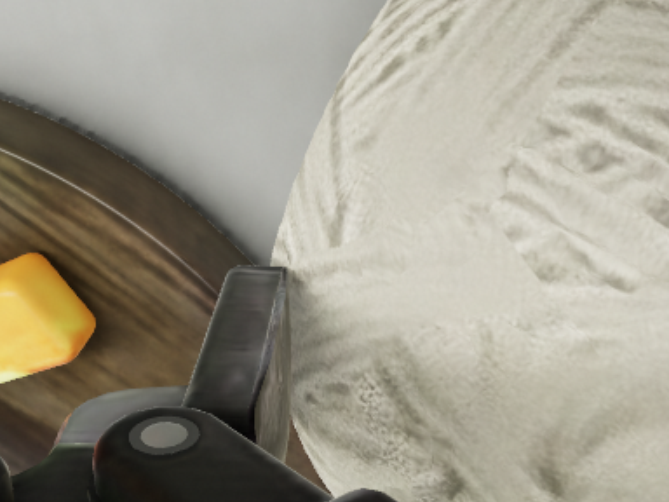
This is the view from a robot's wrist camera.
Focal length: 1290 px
**From this vantage point, how far off is the small orange toy at (46, 332)?**
around 0.198 meters

**Depth of the point at (650, 244) from the viewer?**
around 0.126 meters

**More than 0.3 meters between the camera and the point at (328, 316)? Write 1 for yes and 0 for no.**
0

**Is it more than 0.09 meters from the camera to the point at (406, 321)? Write 1 for yes and 0 for no.**
1

**The point at (661, 495) closer than the point at (53, 387)? Write 1 for yes and 0 for no.**
1

**Depth of the point at (171, 129) from the viewer?**
around 0.207 meters

**Quick one: depth of the point at (267, 272)?**
around 0.149 meters

**I'd like to know the distance between the small orange toy at (46, 332) and the point at (650, 244).**
around 0.104 meters

